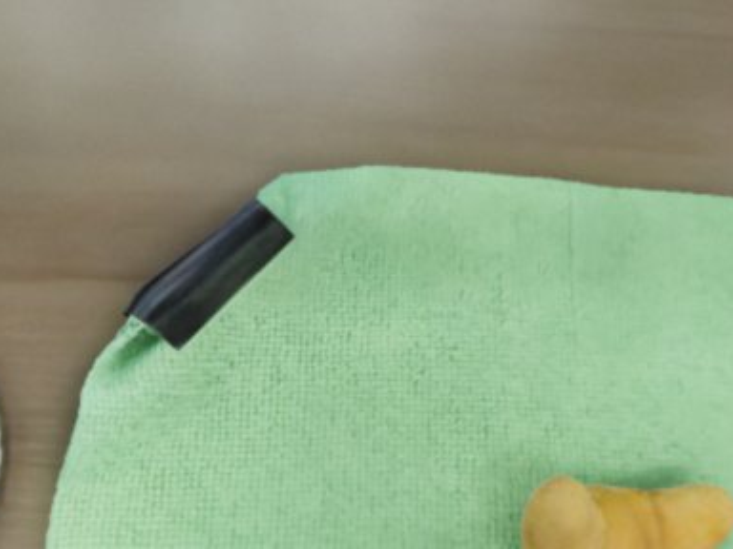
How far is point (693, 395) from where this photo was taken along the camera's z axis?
21.9 cm

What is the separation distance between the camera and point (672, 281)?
23.2cm

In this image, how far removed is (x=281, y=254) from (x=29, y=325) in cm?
7.7

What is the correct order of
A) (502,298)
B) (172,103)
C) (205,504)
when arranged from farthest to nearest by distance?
(172,103) → (502,298) → (205,504)

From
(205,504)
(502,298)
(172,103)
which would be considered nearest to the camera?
(205,504)

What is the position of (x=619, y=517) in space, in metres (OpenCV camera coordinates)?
(0.062, 0.060, 0.182)

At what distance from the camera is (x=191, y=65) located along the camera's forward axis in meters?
0.257

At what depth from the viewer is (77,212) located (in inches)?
9.34

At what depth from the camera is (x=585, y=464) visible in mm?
212

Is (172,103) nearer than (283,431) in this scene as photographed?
No

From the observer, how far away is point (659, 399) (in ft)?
0.718

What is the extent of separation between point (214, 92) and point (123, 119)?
0.031 metres

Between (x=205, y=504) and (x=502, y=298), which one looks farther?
(x=502, y=298)

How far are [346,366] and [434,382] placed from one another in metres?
0.026

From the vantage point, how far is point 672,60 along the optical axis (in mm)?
264

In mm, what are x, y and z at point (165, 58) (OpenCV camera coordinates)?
(-69, -74, 257)

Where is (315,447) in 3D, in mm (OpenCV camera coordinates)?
(-14, 49, 212)

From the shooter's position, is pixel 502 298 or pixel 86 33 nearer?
pixel 502 298

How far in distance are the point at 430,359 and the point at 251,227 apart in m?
0.067

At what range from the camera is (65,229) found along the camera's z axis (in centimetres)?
23.5

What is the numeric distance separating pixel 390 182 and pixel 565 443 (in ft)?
0.316

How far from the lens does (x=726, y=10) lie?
272 mm
